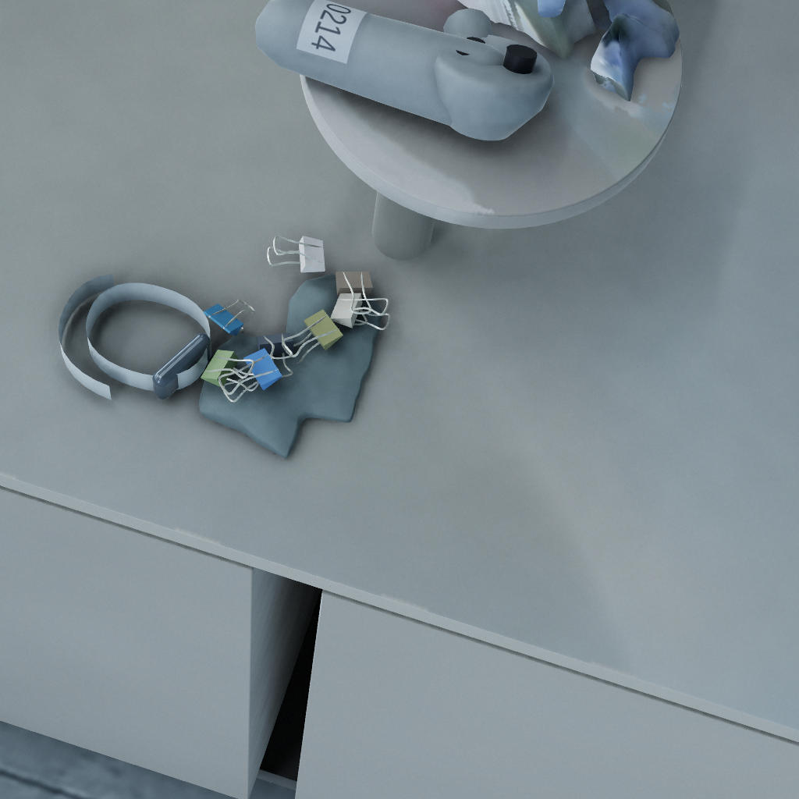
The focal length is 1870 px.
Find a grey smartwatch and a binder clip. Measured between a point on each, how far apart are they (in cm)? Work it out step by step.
Grey smartwatch: at (197, 360), depth: about 97.2 cm
Binder clip: at (343, 314), depth: about 98.4 cm
Gap across the image: about 8.0 cm
Depth gap = 98.4 - 97.2 = 1.2 cm
Distance = sqrt(gap across the image^2 + depth gap^2) = sqrt(8.0^2 + 1.2^2) = 8.1 cm
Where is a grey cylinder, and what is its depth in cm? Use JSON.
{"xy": [383, 55], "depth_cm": 87.5}
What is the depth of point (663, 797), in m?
1.186
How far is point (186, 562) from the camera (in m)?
1.050
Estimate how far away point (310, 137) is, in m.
1.049
